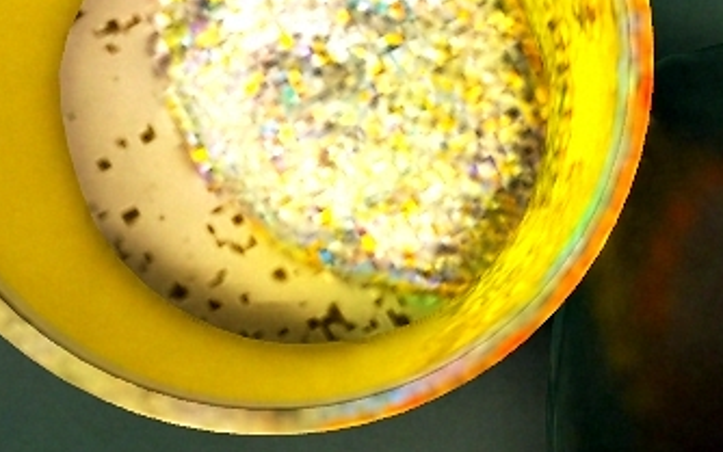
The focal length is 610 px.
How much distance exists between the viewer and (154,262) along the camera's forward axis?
0.317 ft

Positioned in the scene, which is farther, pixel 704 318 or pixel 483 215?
pixel 483 215

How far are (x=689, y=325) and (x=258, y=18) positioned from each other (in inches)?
2.90

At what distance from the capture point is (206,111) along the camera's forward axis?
9.4 centimetres

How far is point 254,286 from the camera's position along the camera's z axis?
0.10 m

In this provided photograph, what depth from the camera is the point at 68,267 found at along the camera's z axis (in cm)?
8.2

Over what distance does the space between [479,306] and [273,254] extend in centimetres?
3.3

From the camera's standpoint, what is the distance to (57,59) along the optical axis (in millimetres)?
96

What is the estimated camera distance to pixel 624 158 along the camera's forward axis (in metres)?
0.06

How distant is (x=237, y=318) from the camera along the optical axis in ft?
0.32

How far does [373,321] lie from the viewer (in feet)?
0.32

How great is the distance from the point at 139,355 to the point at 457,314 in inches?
1.57

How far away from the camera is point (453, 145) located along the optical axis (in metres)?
0.09

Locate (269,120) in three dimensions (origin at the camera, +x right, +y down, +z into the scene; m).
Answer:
(-0.013, -0.016, 0.093)

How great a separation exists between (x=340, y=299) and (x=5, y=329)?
0.04 m

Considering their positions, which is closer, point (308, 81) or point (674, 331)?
point (674, 331)

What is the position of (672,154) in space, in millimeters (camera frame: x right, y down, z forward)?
(35, -8, 66)

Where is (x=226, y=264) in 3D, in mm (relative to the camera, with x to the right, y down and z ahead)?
(-20, 6, 96)

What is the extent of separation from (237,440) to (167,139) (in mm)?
53
